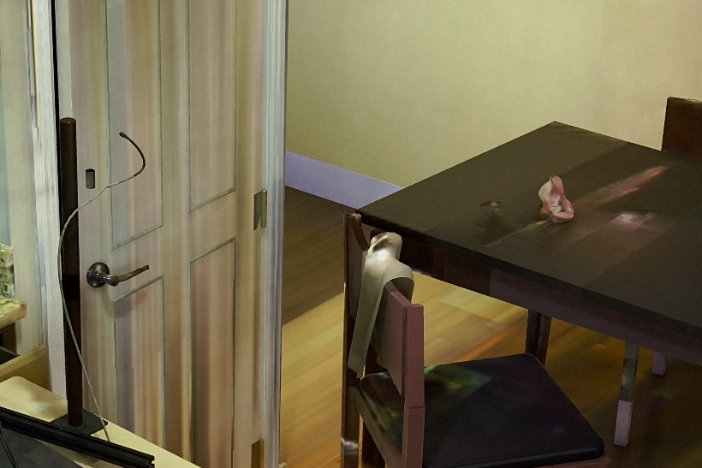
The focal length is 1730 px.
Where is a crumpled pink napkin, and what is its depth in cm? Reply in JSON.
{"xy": [549, 196], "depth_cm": 405.7}
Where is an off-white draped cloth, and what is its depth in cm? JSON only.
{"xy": [383, 251], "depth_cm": 349.6}
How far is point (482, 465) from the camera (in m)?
3.557
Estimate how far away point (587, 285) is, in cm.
378.7
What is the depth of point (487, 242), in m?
3.977
